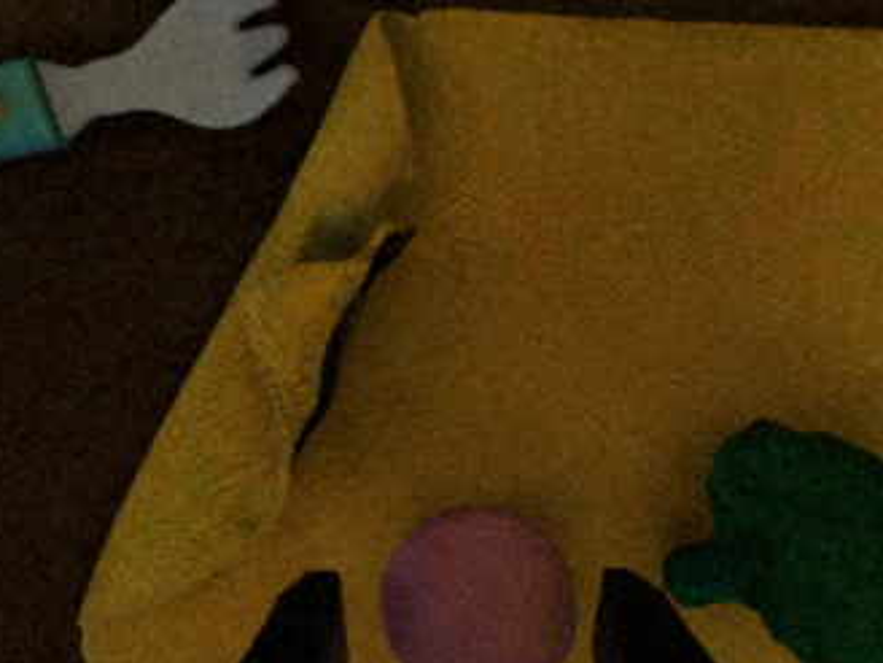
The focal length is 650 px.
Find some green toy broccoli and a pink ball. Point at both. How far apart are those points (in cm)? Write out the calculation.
Green toy broccoli: at (860, 575), depth ~ 10.9 cm
Pink ball: at (440, 596), depth ~ 12.7 cm
Offset in the image plane ~ 7.1 cm
Depth offset = 12.7 - 10.9 = 1.8 cm
Distance = sqrt(offset in the image plane**2 + depth offset**2) = sqrt(7.1**2 + 1.8**2) = 7.3 cm
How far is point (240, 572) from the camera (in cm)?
16.7
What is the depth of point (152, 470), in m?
0.146
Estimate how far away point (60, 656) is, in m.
0.181
